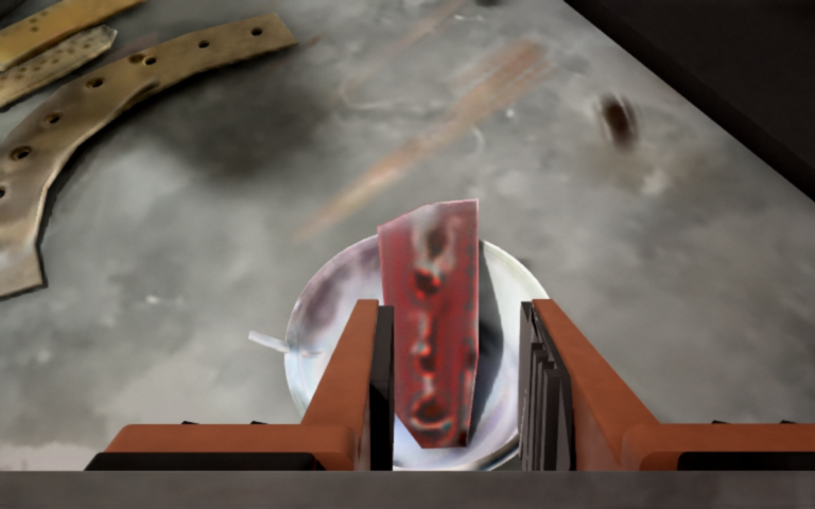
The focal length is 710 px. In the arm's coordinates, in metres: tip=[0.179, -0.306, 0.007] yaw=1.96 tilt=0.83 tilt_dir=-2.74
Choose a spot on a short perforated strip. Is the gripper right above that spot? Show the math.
Short perforated strip: at (29, 70)
Where the gripper would land: (441, 475)
Error right in the picture ~ -0.192 m
Error up in the picture ~ 0.198 m
Picture right, in the arm's axes = (cos(yaw), sin(yaw)) = (cos(1.96), sin(1.96)) = (-0.379, 0.925)
Picture up, in the arm's axes = (-sin(yaw), cos(yaw)) = (-0.925, -0.379)
Move = error right * picture right + error up * picture up = -0.192 * (-0.379, 0.925) + 0.198 * (-0.925, -0.379) = (-0.110, -0.253) m
Target = tip + move = (0.179, -0.306) + (-0.110, -0.253) = (0.069, -0.559) m
Distance to move = sqrt((-0.110)**2 + (-0.253)**2) = 0.276 m
Lined up (within 0.02 m)? 0.276 >= 0.02, so no
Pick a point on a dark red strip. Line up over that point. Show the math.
Dark red strip: at (422, 278)
Where the gripper would land: (441, 475)
Error right in the picture ~ -0.005 m
Error up in the picture ~ 0.062 m
Picture right, in the arm's axes = (cos(yaw), sin(yaw)) = (cos(1.96), sin(1.96)) = (-0.379, 0.925)
Picture up, in the arm's axes = (-sin(yaw), cos(yaw)) = (-0.925, -0.379)
Move = error right * picture right + error up * picture up = -0.005 * (-0.379, 0.925) + 0.062 * (-0.925, -0.379) = (-0.055, -0.028) m
Target = tip + move = (0.179, -0.306) + (-0.055, -0.028) = (0.124, -0.334) m
Distance to move = sqrt((-0.055)**2 + (-0.028)**2) = 0.062 m
Lined up before the move (within 0.02 m)? 0.062 >= 0.02, so no
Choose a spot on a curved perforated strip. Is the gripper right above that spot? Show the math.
Curved perforated strip: at (76, 107)
Where the gripper would land: (441, 475)
Error right in the picture ~ -0.162 m
Error up in the picture ~ 0.171 m
Picture right, in the arm's axes = (cos(yaw), sin(yaw)) = (cos(1.96), sin(1.96)) = (-0.379, 0.925)
Picture up, in the arm's axes = (-sin(yaw), cos(yaw)) = (-0.925, -0.379)
Move = error right * picture right + error up * picture up = -0.162 * (-0.379, 0.925) + 0.171 * (-0.925, -0.379) = (-0.097, -0.215) m
Target = tip + move = (0.179, -0.306) + (-0.097, -0.215) = (0.082, -0.521) m
Distance to move = sqrt((-0.097)**2 + (-0.215)**2) = 0.236 m
Lined up (within 0.02 m)? 0.236 >= 0.02, so no
